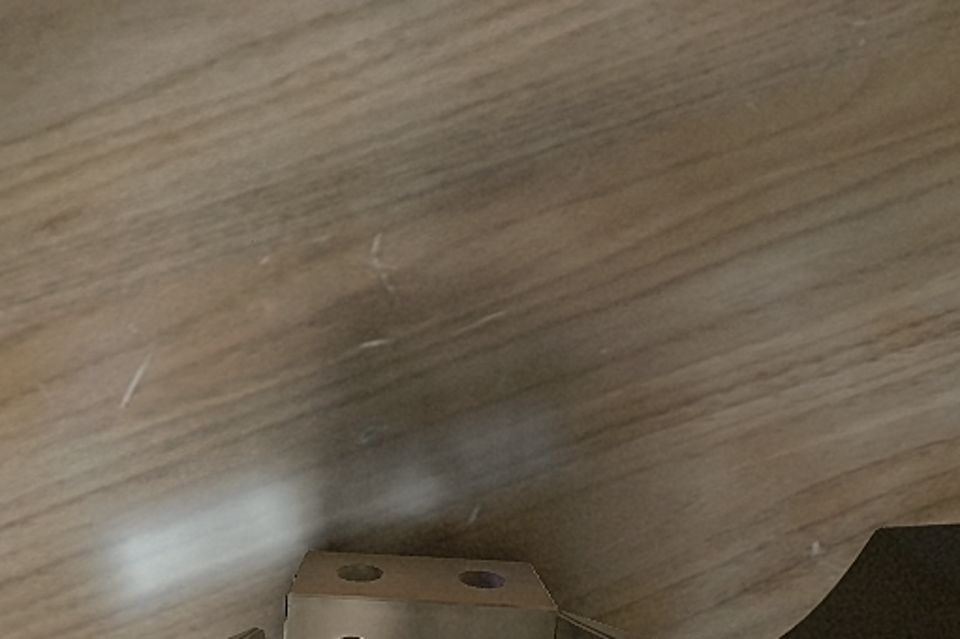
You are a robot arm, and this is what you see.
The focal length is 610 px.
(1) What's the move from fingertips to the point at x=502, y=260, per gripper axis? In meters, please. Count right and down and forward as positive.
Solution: 0.026, -0.082, 0.051
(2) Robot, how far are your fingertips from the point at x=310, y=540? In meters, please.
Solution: 0.036
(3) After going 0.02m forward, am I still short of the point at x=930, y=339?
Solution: Yes.
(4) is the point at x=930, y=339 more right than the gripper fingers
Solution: Yes.
